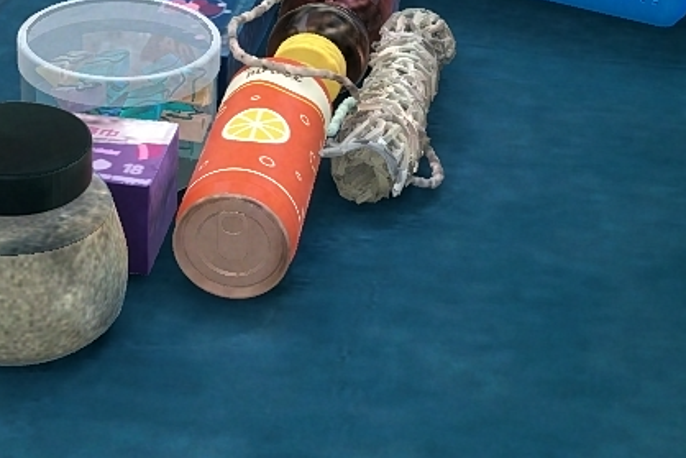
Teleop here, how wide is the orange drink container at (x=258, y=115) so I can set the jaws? Roughly 5.5 centimeters.
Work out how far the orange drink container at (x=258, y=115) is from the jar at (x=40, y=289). Roughly 16.4 centimeters.
